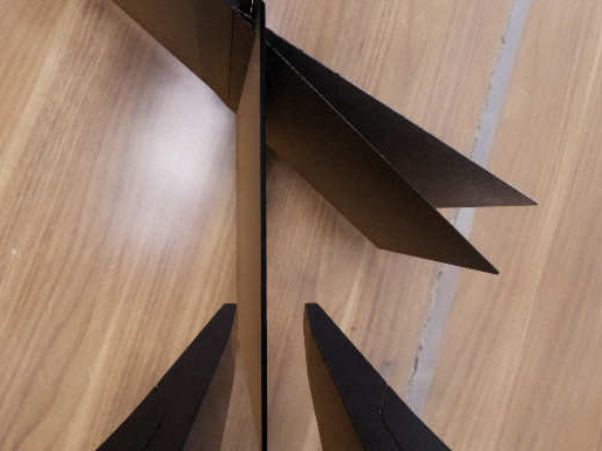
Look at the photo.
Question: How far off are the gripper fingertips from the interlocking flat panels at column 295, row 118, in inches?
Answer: 4.1 in

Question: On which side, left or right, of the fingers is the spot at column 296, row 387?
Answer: Right

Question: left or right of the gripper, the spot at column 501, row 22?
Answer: Right

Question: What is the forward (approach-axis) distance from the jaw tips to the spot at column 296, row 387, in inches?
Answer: 3.6 in

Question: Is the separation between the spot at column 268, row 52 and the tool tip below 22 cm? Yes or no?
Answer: Yes

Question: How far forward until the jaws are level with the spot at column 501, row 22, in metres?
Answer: 0.246 m

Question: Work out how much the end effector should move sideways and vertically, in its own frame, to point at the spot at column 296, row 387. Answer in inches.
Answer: Right 0.9 in; down 6.2 in

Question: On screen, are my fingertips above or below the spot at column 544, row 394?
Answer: Above

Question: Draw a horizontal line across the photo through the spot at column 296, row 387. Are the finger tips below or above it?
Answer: Above

